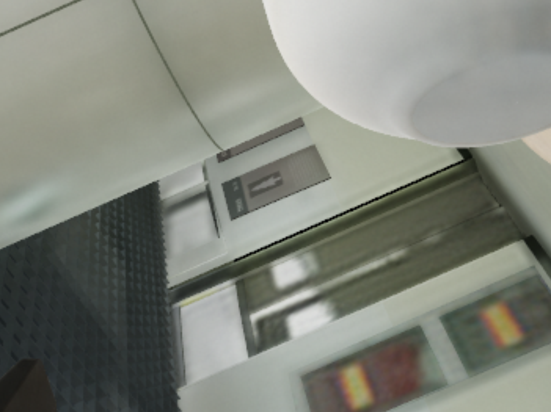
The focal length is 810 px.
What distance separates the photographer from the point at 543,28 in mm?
125

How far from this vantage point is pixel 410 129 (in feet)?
0.486

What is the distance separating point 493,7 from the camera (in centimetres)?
12.3

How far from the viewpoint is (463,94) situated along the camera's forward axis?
0.138m

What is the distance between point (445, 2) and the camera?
0.123m

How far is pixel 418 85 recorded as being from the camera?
135mm

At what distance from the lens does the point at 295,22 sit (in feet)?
0.459

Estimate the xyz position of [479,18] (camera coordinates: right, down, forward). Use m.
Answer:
(0.032, -0.029, 0.124)

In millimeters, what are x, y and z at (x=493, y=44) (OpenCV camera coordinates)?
(34, -26, 126)

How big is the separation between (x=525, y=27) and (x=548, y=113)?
0.028m

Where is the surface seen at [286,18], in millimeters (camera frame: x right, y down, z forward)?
(2, -33, 142)

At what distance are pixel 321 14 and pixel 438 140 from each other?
0.036m

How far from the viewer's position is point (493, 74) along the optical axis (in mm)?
132

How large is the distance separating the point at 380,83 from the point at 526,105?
1.10 inches

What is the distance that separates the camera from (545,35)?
12.6 cm

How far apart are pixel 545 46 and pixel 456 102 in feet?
0.063
